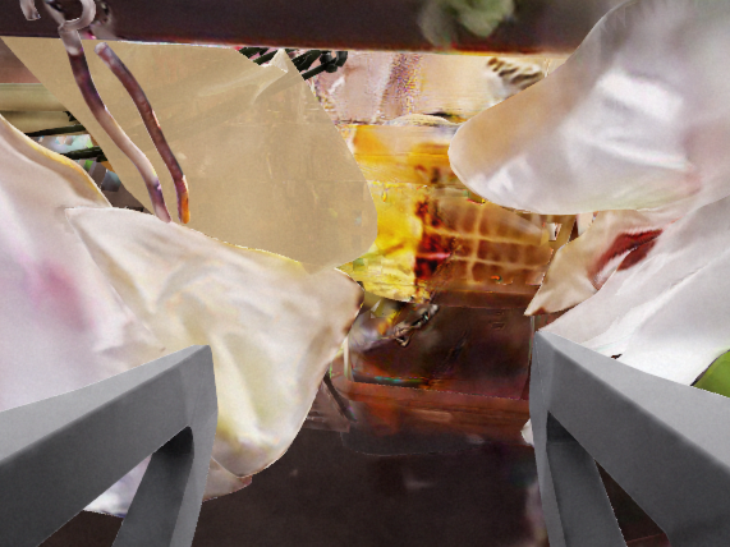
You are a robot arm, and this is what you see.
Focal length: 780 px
Prompt: up or down in the cam view to aim at the point at x=81, y=1
Response: up

Prompt: Should the end effector go left or right so it's aligned with the point at x=133, y=156?
Response: left

Prompt: What lateral offset do the fingertips have to make up to be aligned with the point at x=81, y=1, in cm?
Response: left: 10.4 cm

Prompt: Is the point at x=180, y=208 less than 20 cm from where the fingers end? True or false?
Response: false

Prompt: What's the remaining forward stroke to the point at x=81, y=1, in cm?
Response: approximately 16.4 cm

